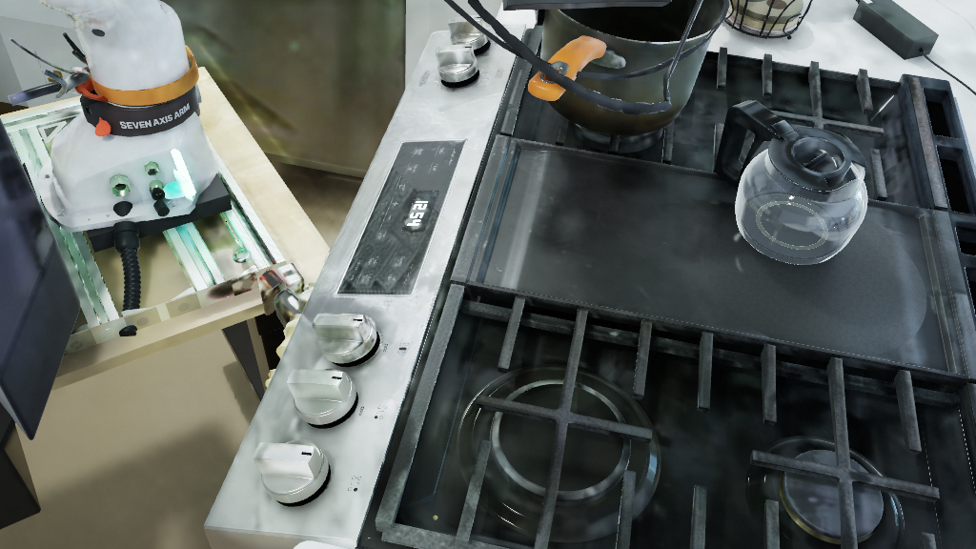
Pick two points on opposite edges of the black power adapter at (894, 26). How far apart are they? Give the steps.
True size: about 5.6 cm
Opposite edges: (883, 42), (906, 11)
Size in the image = sqrt((906 - 883)^2 + (42 - 11)^2) = 39 px
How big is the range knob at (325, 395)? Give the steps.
True size: about 5.4 cm
Opposite edges: (293, 397), (356, 395)
Size in the image = sqrt((356 - 293)^2 + (397 - 395)^2) = 63 px
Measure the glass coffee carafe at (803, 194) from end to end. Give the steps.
True size: about 17.0 cm
Opposite edges: (715, 159), (863, 219)
Size in the image = sqrt((863 - 715)^2 + (219 - 159)^2) = 160 px
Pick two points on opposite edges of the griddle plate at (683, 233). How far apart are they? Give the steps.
True size: about 49.7 cm
Opposite edges: (472, 208), (969, 302)
Size in the image = sqrt((969 - 472)^2 + (302 - 208)^2) = 506 px
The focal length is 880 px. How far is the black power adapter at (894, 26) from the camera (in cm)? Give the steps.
Depth = focal length * true size / size in the image = 880 * 5.6 / 39 = 126.4 cm
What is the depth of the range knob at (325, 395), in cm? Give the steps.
Depth = focal length * true size / size in the image = 880 * 5.4 / 63 = 75.4 cm
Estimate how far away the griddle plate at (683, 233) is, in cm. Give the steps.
Depth = focal length * true size / size in the image = 880 * 49.7 / 506 = 86.4 cm
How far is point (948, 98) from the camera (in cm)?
110.0
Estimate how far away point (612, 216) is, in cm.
91.7
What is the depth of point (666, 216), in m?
0.921
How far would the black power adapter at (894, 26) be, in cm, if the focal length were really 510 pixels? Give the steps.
Depth = focal length * true size / size in the image = 510 * 5.6 / 39 = 73.2 cm
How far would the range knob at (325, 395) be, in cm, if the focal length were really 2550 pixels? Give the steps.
Depth = focal length * true size / size in the image = 2550 * 5.4 / 63 = 218.6 cm
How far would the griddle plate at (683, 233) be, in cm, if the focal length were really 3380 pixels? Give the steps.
Depth = focal length * true size / size in the image = 3380 * 49.7 / 506 = 332.0 cm
